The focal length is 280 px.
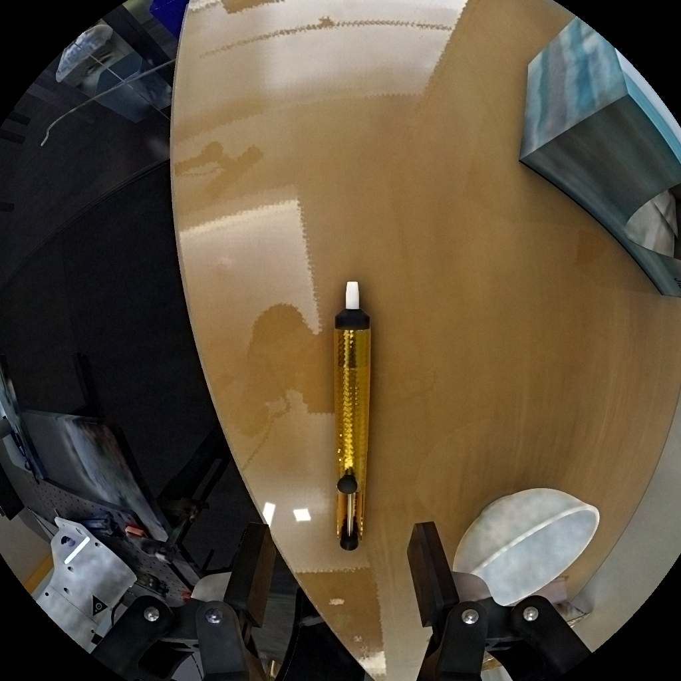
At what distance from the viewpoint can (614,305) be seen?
14.5 centimetres

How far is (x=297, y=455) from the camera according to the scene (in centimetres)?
16.8

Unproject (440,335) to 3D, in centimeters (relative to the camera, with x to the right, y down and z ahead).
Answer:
(5.7, -0.3, 15.1)

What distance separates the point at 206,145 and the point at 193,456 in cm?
67.9

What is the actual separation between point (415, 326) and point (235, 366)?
10.7 centimetres

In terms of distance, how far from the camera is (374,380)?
15.7 cm

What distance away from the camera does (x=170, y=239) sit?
35.23 inches

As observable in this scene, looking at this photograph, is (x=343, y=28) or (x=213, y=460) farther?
(x=213, y=460)

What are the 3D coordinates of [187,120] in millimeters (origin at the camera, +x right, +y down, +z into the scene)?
(-102, -147, 123)

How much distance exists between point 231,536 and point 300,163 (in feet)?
5.610

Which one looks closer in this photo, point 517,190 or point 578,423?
point 517,190

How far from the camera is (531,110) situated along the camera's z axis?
10.9 cm

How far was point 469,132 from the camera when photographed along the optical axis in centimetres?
12.5

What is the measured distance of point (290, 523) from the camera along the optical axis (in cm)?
18.2

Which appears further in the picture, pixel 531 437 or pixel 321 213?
pixel 531 437

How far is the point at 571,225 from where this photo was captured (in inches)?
5.31

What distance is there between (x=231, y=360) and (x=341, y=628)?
398mm
